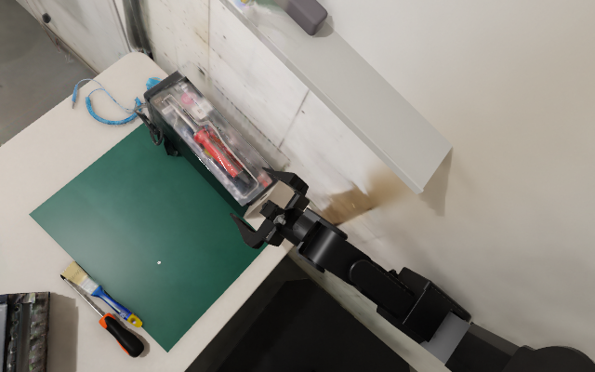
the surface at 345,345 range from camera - 1360 millimetres.
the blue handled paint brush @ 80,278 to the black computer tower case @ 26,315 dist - 138 millimetres.
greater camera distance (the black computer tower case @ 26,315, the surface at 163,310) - The surface at 163,310.
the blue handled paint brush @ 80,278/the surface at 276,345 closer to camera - The blue handled paint brush @ 80,278.
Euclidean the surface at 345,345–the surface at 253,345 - 330 millimetres.
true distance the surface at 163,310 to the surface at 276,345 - 633 millimetres.
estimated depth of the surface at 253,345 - 1293 millimetres.
